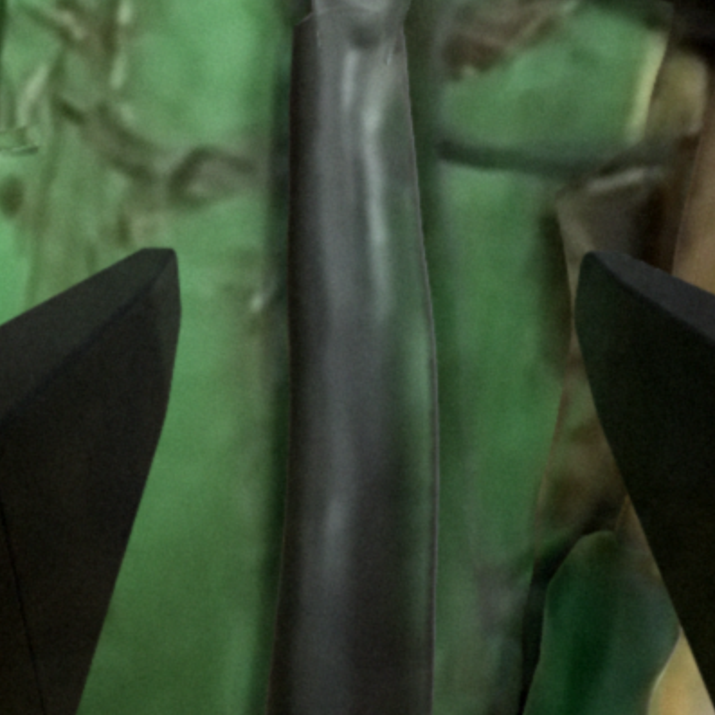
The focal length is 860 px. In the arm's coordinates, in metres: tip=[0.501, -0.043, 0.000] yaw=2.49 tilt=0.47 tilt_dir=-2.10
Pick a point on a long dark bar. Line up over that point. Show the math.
Long dark bar: at (348, 714)
Going straight down, the gripper lands at: (377, 277)
Error right in the image ~ -0.005 m
Error up in the image ~ -0.081 m
Image right, in the arm's axes = (cos(yaw), sin(yaw)) = (cos(2.49), sin(2.49)) = (-0.795, 0.606)
Image up, in the arm's axes = (-sin(yaw), cos(yaw)) = (-0.606, -0.795)
Move = error right * image right + error up * image up = -0.005 * (-0.795, 0.606) + (-0.081) * (-0.606, -0.795) = (0.053, 0.061) m
Target = tip + move = (0.501, -0.043) + (0.053, 0.061) = (0.554, 0.018) m
Length of the move = sqrt(0.053**2 + 0.061**2) = 0.081 m
Lined up already (within 0.02 m)? 0.081 >= 0.02, so no
